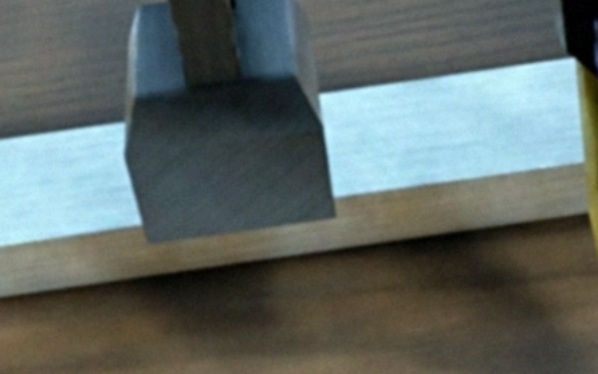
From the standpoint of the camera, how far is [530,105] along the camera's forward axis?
0.268 metres

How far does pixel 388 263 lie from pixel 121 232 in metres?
0.054

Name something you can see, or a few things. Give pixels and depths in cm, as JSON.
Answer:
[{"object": "weight", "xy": [254, 118], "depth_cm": 13.8}]

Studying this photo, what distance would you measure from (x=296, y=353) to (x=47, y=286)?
0.055m

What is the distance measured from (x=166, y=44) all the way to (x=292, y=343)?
0.364ft

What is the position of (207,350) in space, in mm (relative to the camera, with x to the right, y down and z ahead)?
(-18, 31, 245)

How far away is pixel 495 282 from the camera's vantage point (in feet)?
0.825

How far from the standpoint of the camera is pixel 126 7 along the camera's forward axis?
34.5cm

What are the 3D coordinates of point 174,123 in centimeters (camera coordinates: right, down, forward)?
(-1.3, -0.7, 13.8)

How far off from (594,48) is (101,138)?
15.5 cm

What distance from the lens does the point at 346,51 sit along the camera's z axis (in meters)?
0.318

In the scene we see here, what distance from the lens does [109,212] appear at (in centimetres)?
25.5

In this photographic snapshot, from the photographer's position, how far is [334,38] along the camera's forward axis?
12.73 inches

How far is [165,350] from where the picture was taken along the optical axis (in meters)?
0.246

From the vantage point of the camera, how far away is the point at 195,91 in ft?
0.449
